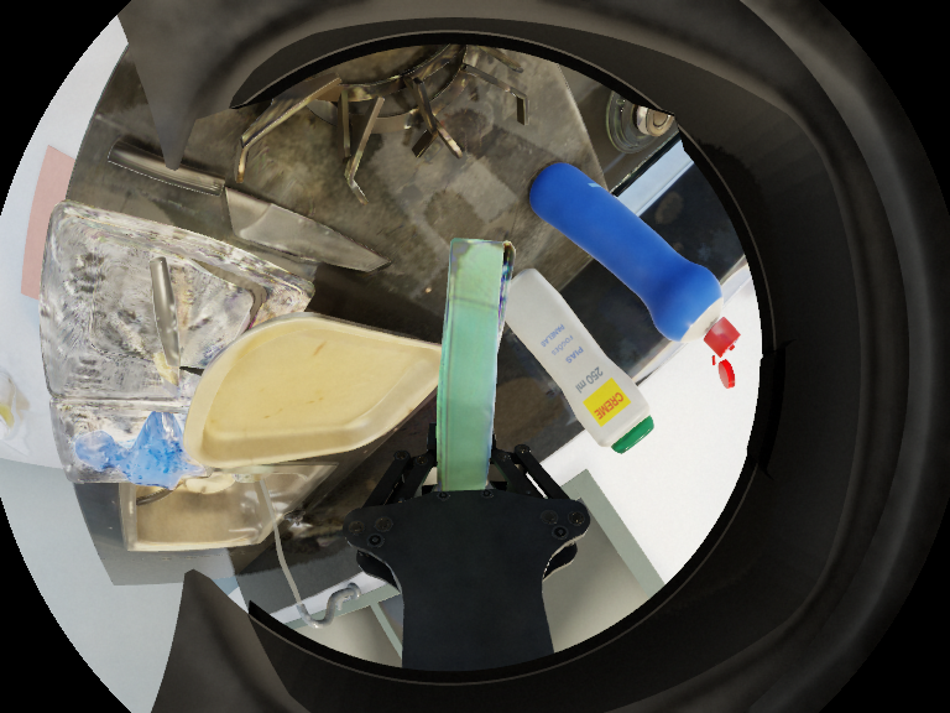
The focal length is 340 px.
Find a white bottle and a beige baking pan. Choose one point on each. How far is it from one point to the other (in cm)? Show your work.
White bottle: pixel (603, 402), depth ≈ 33.6 cm
Beige baking pan: pixel (369, 383), depth ≈ 42.4 cm
Gap in the image plane ≈ 27.0 cm
Depth gap = 42.4 - 33.6 = 8.8 cm
Total distance = √(gap in the image plane² + depth gap²) = √(27.0² + 8.8²) = 28.4 cm
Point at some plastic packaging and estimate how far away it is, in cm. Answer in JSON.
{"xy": [170, 459], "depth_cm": 26.0}
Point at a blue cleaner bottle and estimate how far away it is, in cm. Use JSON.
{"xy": [606, 223], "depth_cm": 26.0}
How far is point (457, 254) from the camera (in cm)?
11.8
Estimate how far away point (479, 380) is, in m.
0.130
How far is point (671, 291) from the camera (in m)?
0.220
